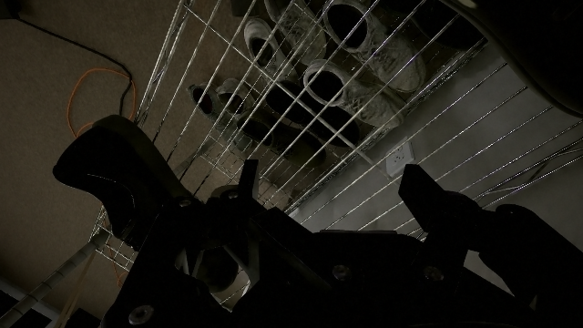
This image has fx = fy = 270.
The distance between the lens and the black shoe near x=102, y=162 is 33.2 cm.
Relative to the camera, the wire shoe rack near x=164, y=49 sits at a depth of 30.8 cm.
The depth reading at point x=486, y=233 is 11.3 cm.
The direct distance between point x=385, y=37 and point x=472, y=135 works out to 25.9 cm.
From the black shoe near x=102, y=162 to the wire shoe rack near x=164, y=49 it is 15.8 cm.
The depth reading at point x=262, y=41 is 81.1 cm.
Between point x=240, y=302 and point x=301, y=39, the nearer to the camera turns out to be point x=240, y=302.
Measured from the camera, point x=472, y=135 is 46.3 cm away.
